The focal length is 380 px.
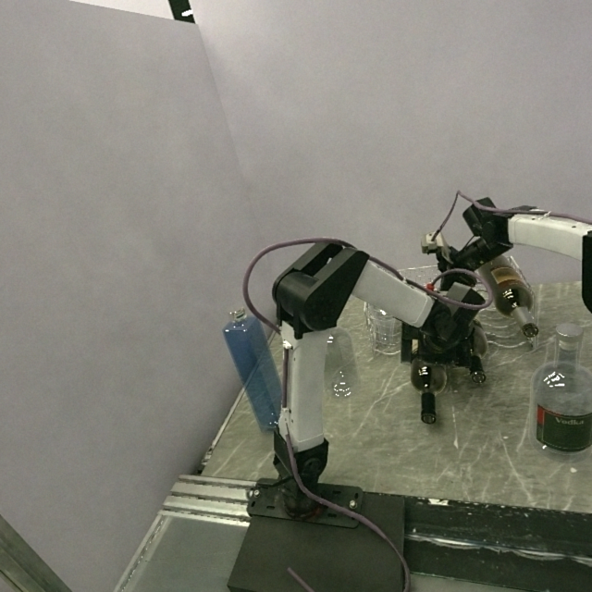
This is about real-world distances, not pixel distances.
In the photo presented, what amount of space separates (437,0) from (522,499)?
3.400 feet

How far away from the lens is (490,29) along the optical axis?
87.8 centimetres

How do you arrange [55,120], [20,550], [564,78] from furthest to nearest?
[564,78], [55,120], [20,550]

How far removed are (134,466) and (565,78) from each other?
1240 mm

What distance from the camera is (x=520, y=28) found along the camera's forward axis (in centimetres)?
86.3

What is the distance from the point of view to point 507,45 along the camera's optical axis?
88.4 centimetres

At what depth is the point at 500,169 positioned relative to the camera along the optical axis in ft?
3.326

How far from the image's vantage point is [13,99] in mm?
548

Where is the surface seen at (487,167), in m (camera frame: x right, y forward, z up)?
(0.511, 1.020, 0.341)

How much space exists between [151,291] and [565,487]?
80.3cm

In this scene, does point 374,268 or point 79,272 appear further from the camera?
point 79,272

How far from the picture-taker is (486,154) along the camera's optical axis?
1.005 m

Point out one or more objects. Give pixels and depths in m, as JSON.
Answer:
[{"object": "blue square bottle", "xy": [266, 411], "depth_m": 0.813}, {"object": "wire wine rack", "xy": [366, 315], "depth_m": 0.942}]

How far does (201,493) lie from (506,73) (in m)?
1.157

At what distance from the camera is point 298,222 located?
1236 mm

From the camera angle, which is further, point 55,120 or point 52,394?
point 55,120

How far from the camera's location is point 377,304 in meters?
0.578

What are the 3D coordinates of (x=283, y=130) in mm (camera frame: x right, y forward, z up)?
(-36, 1106, 477)
